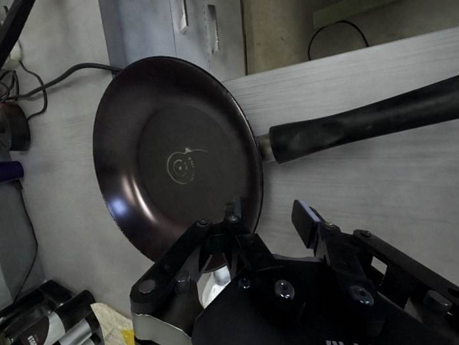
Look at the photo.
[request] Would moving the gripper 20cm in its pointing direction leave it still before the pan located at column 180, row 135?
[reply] nope
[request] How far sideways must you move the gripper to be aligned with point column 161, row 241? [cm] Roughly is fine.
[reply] 16cm to the left
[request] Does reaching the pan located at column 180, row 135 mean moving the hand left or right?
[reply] left
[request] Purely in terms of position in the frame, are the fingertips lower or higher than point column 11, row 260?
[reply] higher
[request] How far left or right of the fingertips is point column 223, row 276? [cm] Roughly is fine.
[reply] 4cm to the left
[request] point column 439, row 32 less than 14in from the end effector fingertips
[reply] yep
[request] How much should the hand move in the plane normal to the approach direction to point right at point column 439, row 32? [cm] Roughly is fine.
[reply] 15cm to the right, then 15cm up
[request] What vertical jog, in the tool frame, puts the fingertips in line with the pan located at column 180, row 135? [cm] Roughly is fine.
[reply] 5cm up
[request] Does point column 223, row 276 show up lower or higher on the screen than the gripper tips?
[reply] lower
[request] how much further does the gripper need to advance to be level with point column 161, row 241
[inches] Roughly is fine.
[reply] 5in
